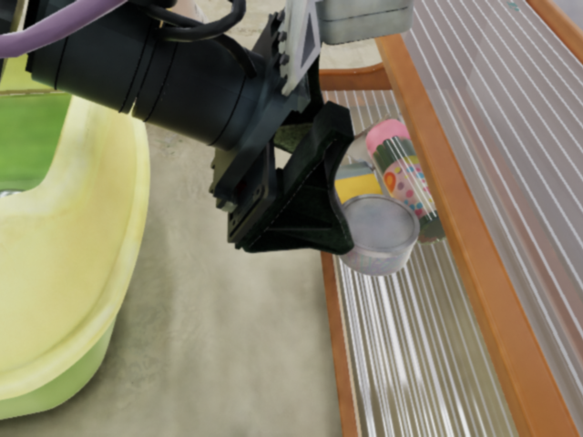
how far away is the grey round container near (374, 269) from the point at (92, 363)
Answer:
Approx. 207 mm.
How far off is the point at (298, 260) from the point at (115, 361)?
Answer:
Approx. 162 mm.
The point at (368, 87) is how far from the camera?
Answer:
Approx. 555 mm.
